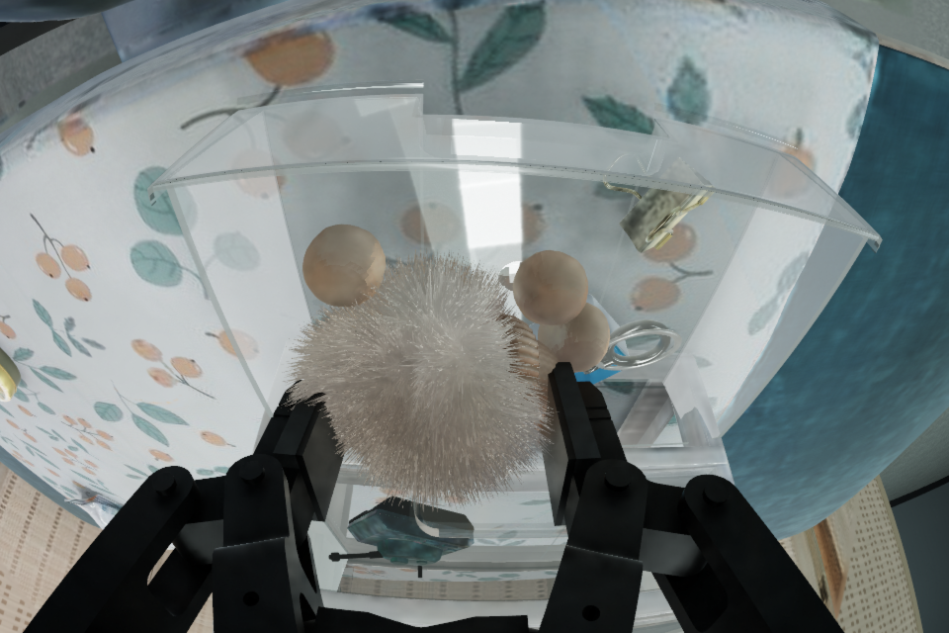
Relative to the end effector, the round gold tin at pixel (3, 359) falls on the left.
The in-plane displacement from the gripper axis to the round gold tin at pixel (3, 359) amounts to 38.0 centimeters to the left and 7.0 centimeters down.
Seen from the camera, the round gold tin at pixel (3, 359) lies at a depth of 24.2 centimeters.
